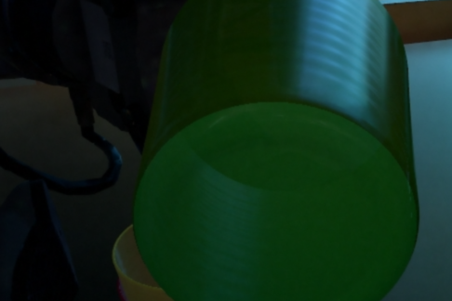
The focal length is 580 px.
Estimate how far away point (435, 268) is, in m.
0.474
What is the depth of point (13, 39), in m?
0.251
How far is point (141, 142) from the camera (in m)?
0.215
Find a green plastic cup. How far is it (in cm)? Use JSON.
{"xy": [266, 88], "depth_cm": 10.2}
